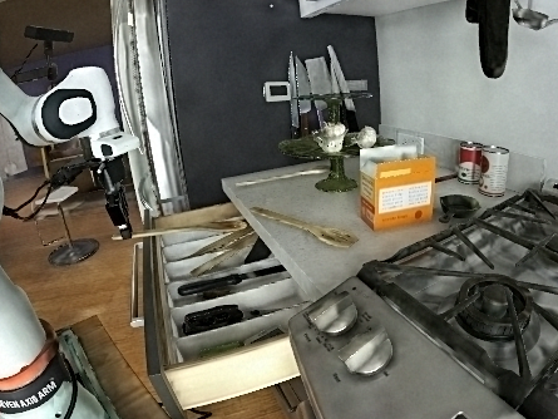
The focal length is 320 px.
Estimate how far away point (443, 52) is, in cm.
82.9
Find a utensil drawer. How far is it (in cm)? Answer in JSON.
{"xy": [183, 385], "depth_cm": 39.8}
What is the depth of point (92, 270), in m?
2.158
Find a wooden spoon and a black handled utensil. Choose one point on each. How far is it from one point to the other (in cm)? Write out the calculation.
Wooden spoon: at (222, 227), depth ≈ 69.8 cm
Black handled utensil: at (197, 286), depth ≈ 61.8 cm
Difference in the image plane ≈ 12.0 cm
Depth difference = 69.8 - 61.8 = 8.0 cm
Distance = √(difference in the image plane² + depth difference²) = √(12.0² + 8.0²) = 14.4 cm
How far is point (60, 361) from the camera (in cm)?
29.3
